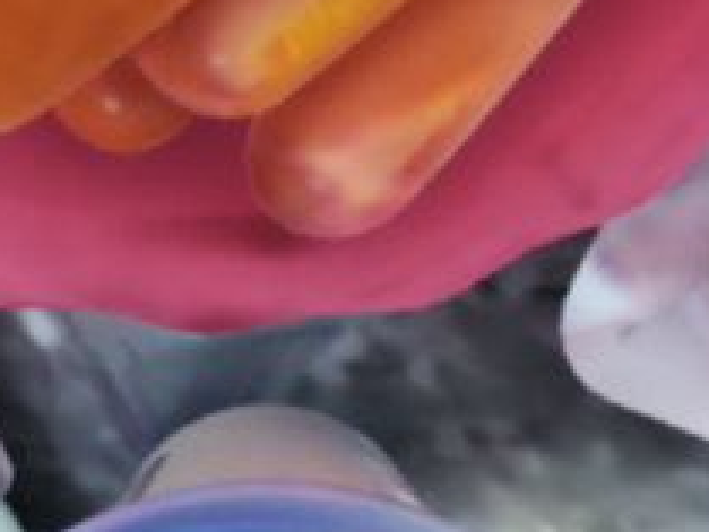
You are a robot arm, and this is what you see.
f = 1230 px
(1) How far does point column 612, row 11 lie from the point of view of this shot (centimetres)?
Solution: about 17.3 cm
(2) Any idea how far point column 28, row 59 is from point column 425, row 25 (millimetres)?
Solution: about 50 mm
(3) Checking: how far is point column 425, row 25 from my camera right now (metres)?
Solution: about 0.146 m
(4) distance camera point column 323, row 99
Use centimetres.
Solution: about 14.6 cm
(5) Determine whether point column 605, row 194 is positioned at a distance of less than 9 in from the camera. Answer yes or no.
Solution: yes
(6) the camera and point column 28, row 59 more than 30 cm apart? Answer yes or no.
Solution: no
